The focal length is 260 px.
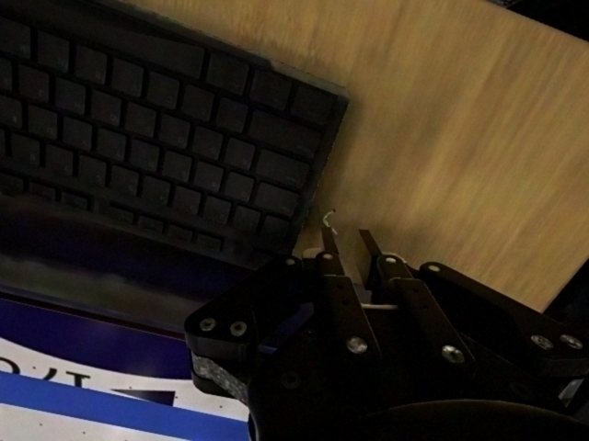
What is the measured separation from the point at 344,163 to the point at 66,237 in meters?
0.189

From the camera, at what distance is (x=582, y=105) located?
16.8cm

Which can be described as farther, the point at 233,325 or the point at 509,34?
the point at 509,34

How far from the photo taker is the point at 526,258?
0.210m

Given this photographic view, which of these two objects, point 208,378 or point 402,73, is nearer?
point 208,378

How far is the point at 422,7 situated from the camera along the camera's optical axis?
151 millimetres

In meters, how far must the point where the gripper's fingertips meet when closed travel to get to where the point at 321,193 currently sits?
0.041

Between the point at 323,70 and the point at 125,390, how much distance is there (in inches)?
8.64

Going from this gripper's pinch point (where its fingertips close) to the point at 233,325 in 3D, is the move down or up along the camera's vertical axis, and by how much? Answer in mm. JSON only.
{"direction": "down", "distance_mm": 19}

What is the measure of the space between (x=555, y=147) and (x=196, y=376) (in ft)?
0.815

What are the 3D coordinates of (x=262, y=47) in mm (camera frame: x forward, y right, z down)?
(160, -19, -105)

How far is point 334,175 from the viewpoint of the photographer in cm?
18.8

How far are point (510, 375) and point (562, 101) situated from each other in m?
0.187

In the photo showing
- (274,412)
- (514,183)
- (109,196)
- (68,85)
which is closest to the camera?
(274,412)

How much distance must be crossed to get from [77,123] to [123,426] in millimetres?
180

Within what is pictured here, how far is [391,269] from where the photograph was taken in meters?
0.119

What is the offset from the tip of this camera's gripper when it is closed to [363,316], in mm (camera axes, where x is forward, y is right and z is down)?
(-90, -10, 16)

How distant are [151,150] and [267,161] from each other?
0.067m

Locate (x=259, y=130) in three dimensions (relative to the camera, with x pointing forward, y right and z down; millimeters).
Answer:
(149, -20, -51)

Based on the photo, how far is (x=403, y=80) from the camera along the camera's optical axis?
0.165 m

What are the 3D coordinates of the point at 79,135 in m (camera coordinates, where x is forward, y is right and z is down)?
(0.151, -0.123, -0.049)

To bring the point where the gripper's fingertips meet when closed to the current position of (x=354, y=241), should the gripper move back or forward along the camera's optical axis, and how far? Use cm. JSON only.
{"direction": "forward", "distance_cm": 3.4}

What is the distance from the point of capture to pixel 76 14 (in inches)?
5.15

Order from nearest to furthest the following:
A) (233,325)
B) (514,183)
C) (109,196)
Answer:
(233,325) → (109,196) → (514,183)

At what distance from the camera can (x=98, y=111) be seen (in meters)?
0.146

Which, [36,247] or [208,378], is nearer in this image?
[208,378]

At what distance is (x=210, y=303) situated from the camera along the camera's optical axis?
94 mm
